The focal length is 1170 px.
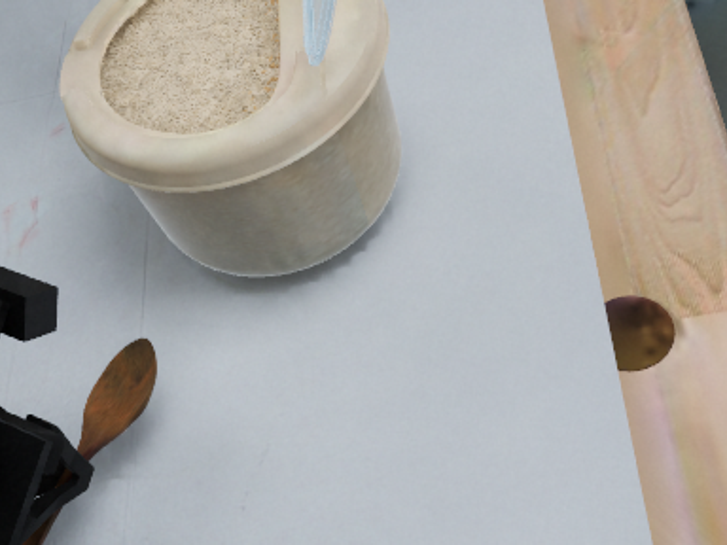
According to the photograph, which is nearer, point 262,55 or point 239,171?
point 239,171

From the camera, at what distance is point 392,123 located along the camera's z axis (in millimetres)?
750

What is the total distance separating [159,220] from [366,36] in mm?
180

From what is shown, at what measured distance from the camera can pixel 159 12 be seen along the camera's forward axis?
75.2cm

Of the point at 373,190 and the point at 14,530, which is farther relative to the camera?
the point at 373,190

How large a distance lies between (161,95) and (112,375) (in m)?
0.17

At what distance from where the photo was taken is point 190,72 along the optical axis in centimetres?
71.3

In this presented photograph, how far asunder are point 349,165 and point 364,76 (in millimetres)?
62

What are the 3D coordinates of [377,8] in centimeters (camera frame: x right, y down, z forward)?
(0.8, -15.6, 68.8)

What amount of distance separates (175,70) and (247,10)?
0.202ft

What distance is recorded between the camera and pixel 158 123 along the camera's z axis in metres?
0.69

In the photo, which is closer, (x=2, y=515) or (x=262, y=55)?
(x=2, y=515)

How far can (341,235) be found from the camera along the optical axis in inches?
29.17

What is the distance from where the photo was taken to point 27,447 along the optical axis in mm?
572

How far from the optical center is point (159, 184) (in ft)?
2.18

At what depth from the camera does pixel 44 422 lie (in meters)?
0.61

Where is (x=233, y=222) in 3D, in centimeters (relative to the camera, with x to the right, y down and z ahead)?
(-7.8, -3.0, 70.3)
